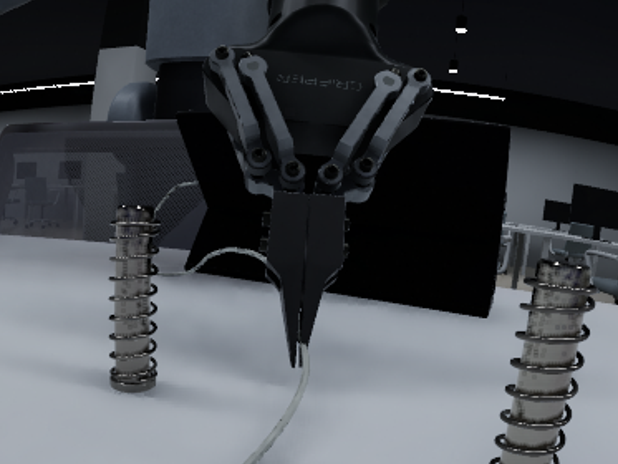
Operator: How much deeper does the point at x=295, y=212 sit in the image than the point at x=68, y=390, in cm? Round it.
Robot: About 3 cm
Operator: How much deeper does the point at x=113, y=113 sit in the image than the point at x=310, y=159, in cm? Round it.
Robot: About 43 cm
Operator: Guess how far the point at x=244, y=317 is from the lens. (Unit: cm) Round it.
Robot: About 27 cm
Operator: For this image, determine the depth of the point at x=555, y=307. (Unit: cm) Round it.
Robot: About 9 cm
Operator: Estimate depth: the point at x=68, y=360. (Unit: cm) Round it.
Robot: About 18 cm
